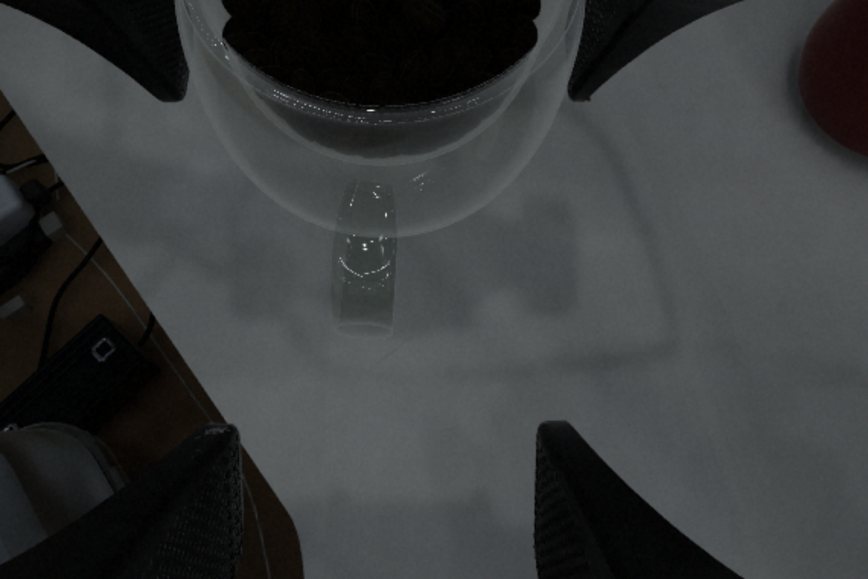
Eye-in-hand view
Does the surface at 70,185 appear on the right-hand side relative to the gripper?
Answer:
No.
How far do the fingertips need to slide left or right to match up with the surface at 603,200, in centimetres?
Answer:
Right by 9.6cm.
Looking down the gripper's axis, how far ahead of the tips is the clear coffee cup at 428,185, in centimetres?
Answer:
4.5cm.
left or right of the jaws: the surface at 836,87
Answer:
Right.
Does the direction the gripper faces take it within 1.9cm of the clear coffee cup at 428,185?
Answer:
No.
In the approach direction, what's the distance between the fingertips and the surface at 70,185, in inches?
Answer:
9.5in.
